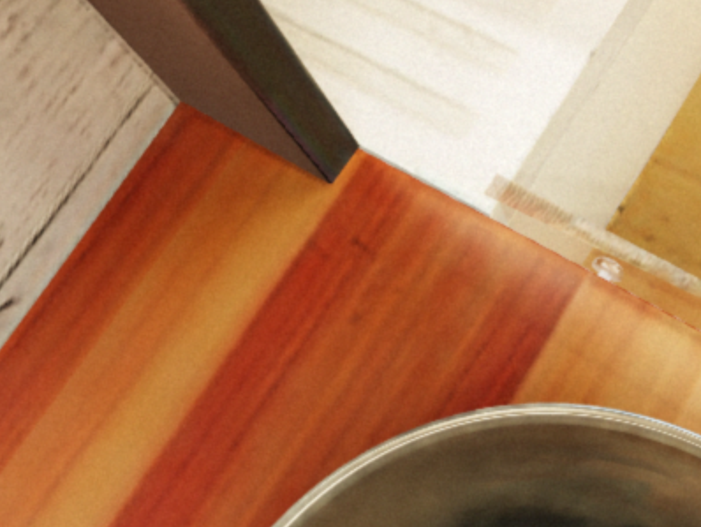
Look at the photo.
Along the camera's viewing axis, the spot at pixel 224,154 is 240mm out.
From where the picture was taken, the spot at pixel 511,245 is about 212mm away.
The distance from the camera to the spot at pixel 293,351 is 218mm.
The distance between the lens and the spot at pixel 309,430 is 211mm.
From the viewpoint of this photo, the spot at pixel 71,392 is 230mm away.
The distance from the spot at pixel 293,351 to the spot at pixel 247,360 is 10mm.
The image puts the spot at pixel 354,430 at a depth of 208mm.
